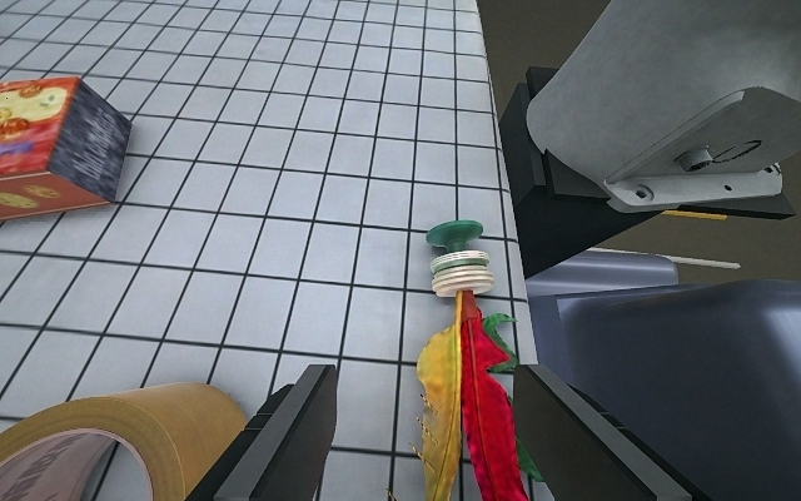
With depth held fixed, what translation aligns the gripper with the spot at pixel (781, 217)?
right by 0.32 m, up by 0.06 m

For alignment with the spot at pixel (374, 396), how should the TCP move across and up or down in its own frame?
left by 0.02 m, down by 0.05 m

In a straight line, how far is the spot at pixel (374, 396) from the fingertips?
about 0.09 m

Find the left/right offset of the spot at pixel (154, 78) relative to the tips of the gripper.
left by 0.26 m

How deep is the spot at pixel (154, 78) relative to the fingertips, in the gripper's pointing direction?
about 0.19 m

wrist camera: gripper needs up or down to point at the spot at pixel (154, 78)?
up

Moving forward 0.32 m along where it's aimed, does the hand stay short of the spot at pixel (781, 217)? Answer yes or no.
no

